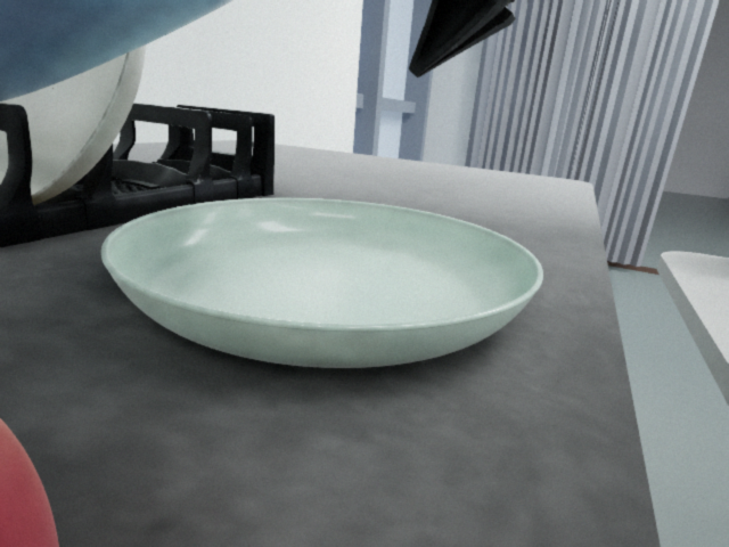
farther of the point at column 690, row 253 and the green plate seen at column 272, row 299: the point at column 690, row 253
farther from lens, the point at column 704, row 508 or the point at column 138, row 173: the point at column 704, row 508
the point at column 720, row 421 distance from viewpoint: 145 centimeters
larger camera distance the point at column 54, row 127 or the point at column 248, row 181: the point at column 248, row 181
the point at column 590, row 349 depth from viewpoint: 19 centimeters
